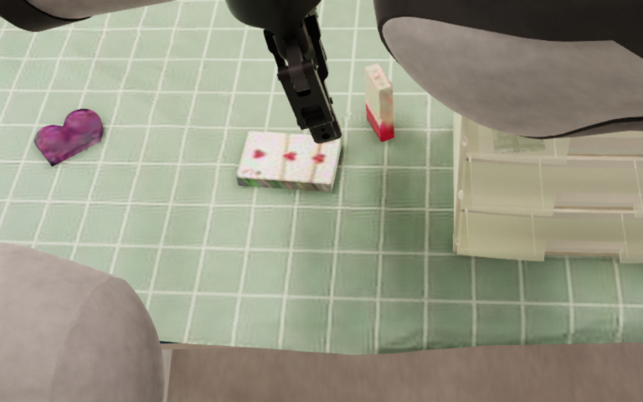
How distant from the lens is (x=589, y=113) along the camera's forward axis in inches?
10.22

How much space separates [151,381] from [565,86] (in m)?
0.190

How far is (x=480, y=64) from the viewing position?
0.263 m

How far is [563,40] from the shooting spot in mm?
233

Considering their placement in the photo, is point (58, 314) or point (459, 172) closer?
point (58, 314)

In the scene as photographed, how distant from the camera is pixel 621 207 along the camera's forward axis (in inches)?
28.38

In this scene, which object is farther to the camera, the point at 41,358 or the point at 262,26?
the point at 262,26

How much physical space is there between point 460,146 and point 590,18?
463 mm

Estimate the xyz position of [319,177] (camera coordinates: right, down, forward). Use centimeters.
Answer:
(-0.2, -2.2, 83.6)

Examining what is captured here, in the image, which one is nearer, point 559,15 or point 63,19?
point 559,15

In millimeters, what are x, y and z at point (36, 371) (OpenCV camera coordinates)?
(-96, 58, 312)

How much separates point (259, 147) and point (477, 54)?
0.611 metres

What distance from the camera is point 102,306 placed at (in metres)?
0.335

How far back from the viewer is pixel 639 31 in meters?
0.210

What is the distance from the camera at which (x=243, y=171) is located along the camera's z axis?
84.7cm

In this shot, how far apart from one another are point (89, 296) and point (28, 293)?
0.82 inches

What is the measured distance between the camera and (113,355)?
12.97 inches

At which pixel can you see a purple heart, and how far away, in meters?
(85, 122), 0.906 meters
